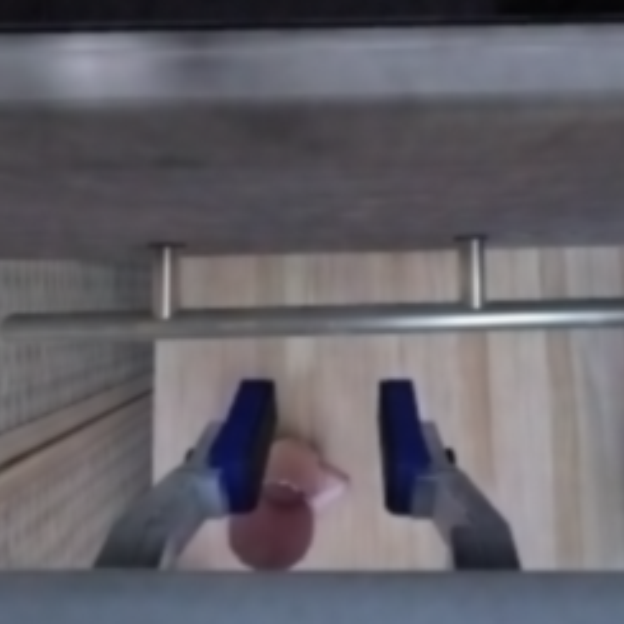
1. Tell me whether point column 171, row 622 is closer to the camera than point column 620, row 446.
Yes.
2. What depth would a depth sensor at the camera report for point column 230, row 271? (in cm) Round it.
47 cm.
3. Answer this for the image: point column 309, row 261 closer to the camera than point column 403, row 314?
No.
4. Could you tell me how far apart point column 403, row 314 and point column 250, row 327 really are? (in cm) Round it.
5 cm.
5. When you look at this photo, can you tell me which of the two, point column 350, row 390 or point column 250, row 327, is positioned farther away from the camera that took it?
Point column 350, row 390.
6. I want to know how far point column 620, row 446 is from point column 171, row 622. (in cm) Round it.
54 cm.
